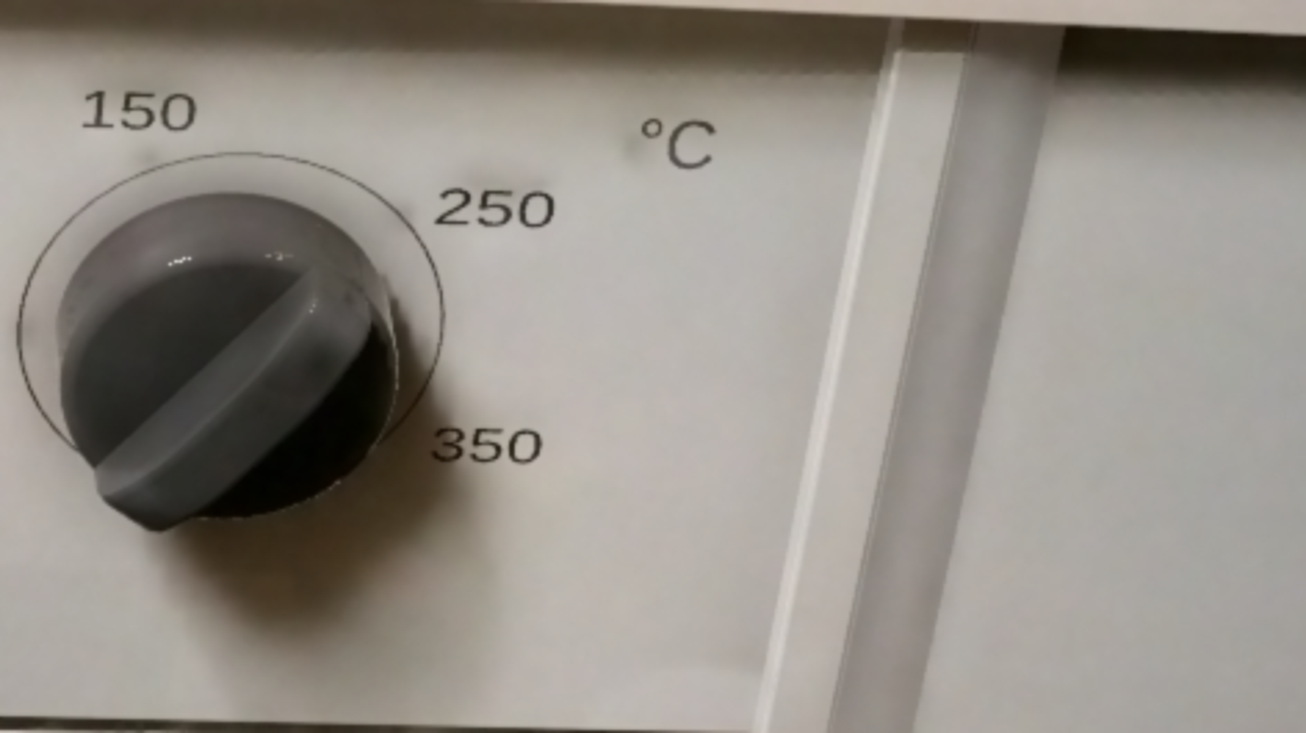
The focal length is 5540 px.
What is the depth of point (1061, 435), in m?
0.678
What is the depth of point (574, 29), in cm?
63.5
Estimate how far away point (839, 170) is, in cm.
65.1
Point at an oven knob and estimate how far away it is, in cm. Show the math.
Position in the image: (189, 330)
Edges: (58, 383), (392, 328)
Size in the image = sqrt((392 - 58)**2 + (383 - 328)**2) = 338 px
Physical size ~ 3.9 cm
Depth = focal length * physical size / size in the image = 5540 * 3.9 / 338 = 63.9 cm
